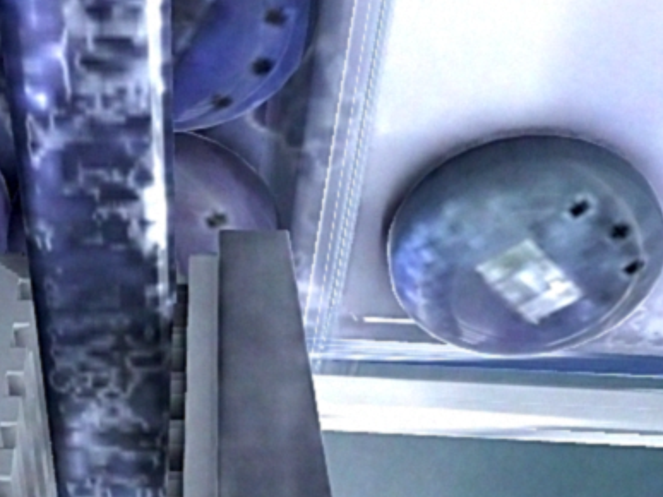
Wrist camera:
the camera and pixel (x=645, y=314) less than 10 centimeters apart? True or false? false
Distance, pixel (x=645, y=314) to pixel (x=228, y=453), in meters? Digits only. 0.095
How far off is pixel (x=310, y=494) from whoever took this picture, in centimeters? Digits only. 9.2
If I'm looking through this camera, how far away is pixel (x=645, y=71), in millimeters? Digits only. 155
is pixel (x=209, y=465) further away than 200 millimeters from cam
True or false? false
